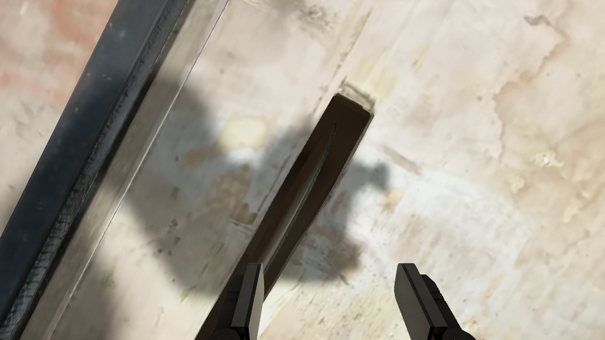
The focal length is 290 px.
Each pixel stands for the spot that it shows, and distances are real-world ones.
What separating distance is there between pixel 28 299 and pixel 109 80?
0.229 meters

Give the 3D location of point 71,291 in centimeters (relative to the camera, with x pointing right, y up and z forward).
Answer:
(-22.4, -11.8, 28.0)

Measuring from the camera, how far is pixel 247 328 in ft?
0.353

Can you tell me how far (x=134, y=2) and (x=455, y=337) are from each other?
295 millimetres

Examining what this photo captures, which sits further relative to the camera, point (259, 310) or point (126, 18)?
point (126, 18)

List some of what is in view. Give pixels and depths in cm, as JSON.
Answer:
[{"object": "long dark bar", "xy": [85, 138], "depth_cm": 24.0}]

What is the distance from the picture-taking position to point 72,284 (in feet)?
0.918

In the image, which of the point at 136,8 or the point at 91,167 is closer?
the point at 136,8

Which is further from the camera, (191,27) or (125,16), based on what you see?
(191,27)

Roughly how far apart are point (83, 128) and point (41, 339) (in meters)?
0.221

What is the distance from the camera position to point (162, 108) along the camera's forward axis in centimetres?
26.3

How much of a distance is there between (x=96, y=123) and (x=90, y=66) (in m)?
0.045

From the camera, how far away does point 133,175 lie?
10.60 inches

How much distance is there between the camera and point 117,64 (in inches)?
9.19

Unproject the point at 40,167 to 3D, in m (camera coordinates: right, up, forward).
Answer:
(-0.218, 0.002, 0.241)

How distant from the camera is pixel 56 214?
0.247 m

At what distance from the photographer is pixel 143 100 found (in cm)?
26.2

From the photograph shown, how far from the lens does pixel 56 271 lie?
278 mm
